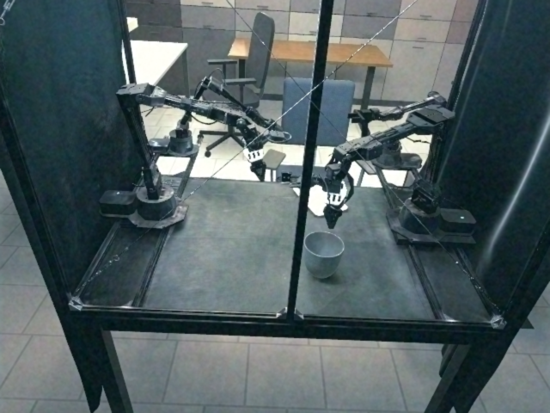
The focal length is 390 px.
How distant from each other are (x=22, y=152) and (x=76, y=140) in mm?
493

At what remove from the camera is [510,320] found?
3.508 feet

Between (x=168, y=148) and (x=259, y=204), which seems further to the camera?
(x=168, y=148)

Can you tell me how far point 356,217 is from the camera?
1514mm

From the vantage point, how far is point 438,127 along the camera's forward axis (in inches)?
43.61

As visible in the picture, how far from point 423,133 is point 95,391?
4.428ft

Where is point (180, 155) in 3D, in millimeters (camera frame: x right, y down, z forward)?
(-434, -234, 1796)

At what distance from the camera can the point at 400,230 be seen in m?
1.383

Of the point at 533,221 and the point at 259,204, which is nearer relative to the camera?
the point at 533,221

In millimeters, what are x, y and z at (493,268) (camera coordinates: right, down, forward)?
(664, 187, 1192)

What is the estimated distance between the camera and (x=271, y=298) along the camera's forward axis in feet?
3.775

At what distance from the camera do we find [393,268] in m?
1.284

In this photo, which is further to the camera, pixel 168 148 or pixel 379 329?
pixel 168 148

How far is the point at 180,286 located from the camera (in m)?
1.170

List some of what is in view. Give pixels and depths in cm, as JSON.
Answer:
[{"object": "grey cup", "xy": [326, 245], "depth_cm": 126.9}]

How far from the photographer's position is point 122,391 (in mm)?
1324

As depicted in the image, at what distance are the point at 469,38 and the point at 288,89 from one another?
111.7 centimetres

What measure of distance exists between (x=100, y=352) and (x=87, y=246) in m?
0.397
